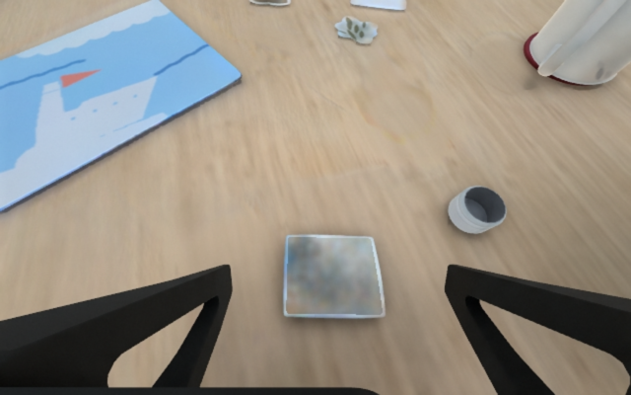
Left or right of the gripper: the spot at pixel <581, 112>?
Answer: Right
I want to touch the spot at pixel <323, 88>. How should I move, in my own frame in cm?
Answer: 0.2 cm left, then 11.1 cm up, then 17.8 cm forward
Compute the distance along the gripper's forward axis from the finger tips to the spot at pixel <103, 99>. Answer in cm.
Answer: 16.1 cm
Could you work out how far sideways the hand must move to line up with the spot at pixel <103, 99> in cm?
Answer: 22.5 cm left
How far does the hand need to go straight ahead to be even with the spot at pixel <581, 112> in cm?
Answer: 15.6 cm
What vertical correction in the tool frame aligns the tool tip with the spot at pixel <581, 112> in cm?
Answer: 8.5 cm up
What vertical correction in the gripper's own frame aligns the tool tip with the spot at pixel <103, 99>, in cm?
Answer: 9.8 cm up
